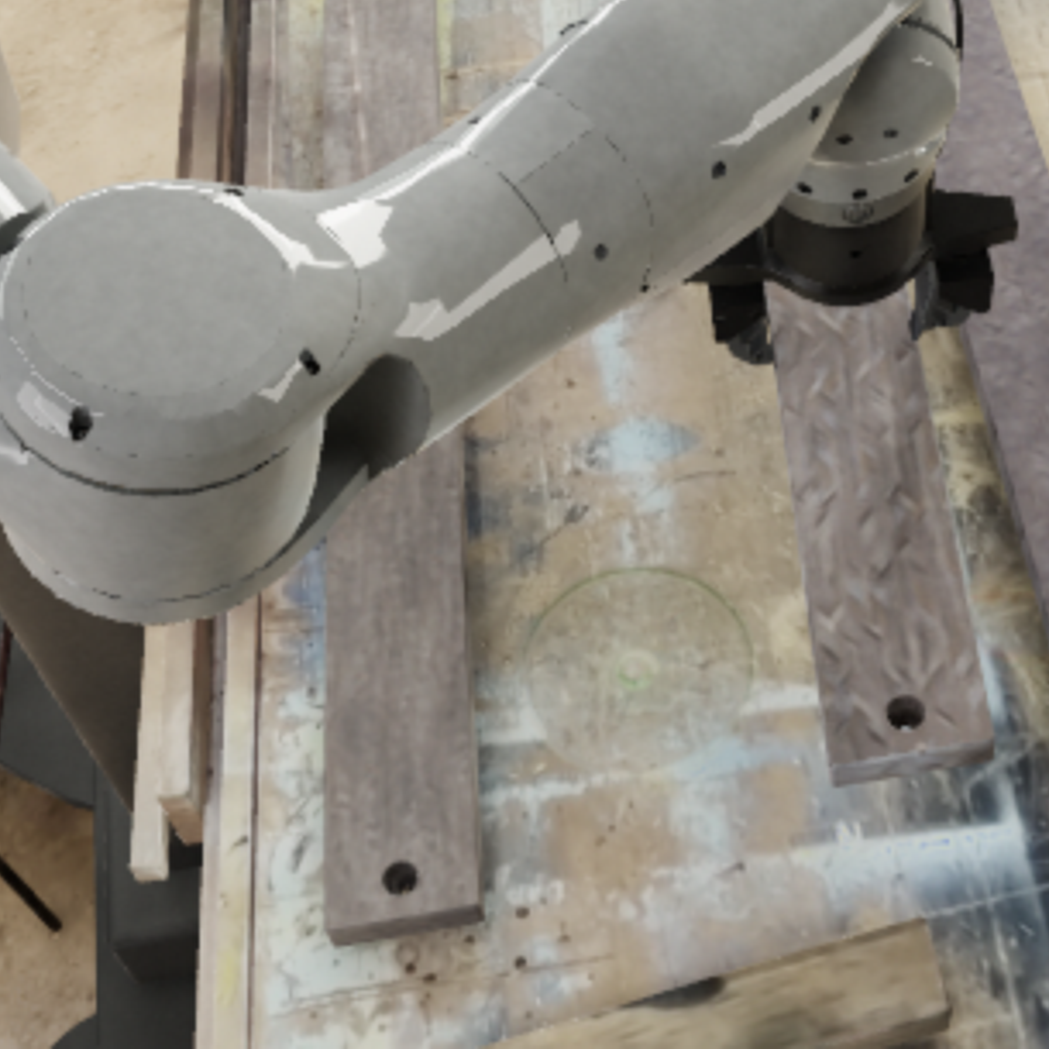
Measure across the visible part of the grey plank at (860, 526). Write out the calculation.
Real span ≈ 7.0 cm
Edge pixels: (798, 535), (952, 513)
Apparent span = √((952 - 798)² + (535 - 513)²) = 156 px
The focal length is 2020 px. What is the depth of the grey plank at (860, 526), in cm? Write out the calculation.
Depth = focal length · real span / apparent span = 2020 · 7.0 / 156 = 90.6 cm
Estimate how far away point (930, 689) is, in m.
0.856
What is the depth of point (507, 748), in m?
0.980
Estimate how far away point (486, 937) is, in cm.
92.2
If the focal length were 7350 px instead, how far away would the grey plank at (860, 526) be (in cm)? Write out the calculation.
Depth = focal length · real span / apparent span = 7350 · 7.0 / 156 = 329.8 cm
